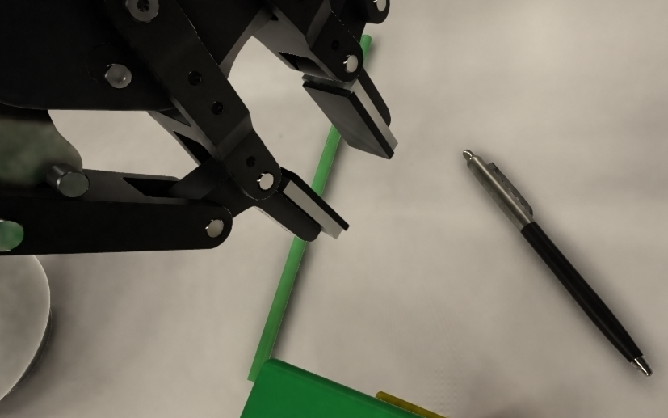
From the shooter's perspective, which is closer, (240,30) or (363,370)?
(240,30)

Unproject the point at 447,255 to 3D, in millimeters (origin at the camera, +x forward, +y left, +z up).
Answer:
(248, -59, -24)

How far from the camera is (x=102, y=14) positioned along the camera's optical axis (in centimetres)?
8.8

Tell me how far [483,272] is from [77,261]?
1.029 feet

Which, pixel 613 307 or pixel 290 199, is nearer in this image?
pixel 290 199

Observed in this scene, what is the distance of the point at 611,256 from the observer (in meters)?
0.213

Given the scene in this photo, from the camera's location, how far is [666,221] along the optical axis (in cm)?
21.0

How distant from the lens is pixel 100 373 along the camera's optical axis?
0.315 meters

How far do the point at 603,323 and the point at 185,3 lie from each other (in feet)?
0.629

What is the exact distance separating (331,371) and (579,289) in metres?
0.124

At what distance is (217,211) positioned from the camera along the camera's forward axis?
0.125m

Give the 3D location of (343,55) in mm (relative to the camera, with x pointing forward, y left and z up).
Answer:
(137, -3, 44)

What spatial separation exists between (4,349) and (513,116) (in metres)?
0.332

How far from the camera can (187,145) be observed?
135 mm

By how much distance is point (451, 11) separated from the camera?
33.2 cm

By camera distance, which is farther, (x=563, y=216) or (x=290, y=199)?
(x=563, y=216)

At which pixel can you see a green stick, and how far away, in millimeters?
(295, 257), 281 millimeters

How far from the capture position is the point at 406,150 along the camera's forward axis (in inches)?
11.48
